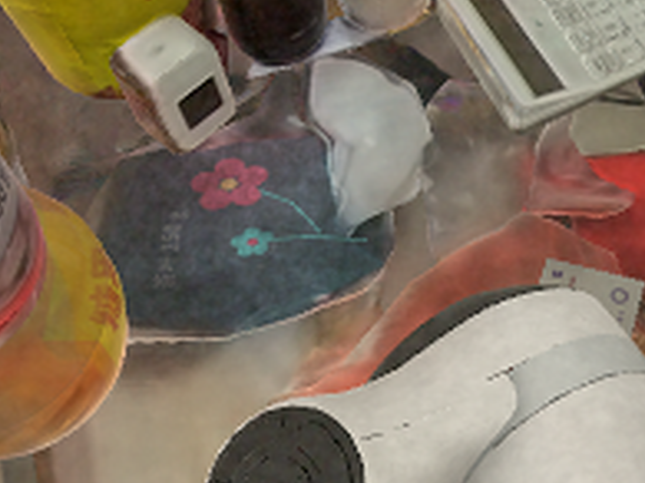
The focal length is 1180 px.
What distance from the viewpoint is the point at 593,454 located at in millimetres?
389

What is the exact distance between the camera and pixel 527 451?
0.399 metres

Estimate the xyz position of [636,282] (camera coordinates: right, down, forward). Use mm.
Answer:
(197, 26, 723)

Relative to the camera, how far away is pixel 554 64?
30.74 inches

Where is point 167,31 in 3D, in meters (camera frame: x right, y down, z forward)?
(-0.096, -0.130, 0.758)

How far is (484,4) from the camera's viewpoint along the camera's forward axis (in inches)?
31.59

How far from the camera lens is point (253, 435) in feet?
1.352

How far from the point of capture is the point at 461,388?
1.349ft

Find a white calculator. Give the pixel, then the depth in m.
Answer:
[640, 11], 0.798 m

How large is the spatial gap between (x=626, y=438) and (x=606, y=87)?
0.432 m

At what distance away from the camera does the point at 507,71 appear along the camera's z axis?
0.770 metres

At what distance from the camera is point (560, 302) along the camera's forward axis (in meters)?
0.435
